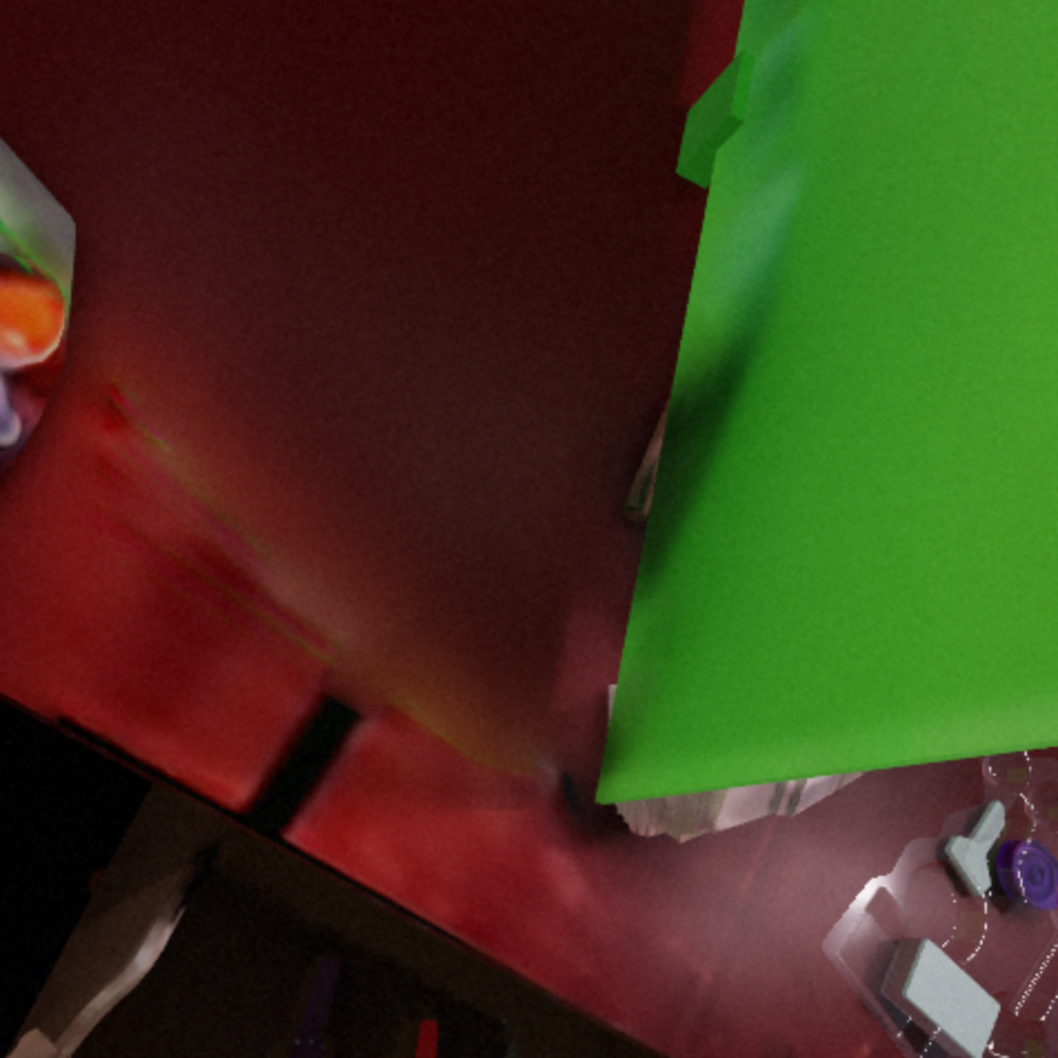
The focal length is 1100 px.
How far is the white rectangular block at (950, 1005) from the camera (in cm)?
52.3
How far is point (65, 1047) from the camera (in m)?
0.441
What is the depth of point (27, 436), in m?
0.397
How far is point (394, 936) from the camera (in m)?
0.809
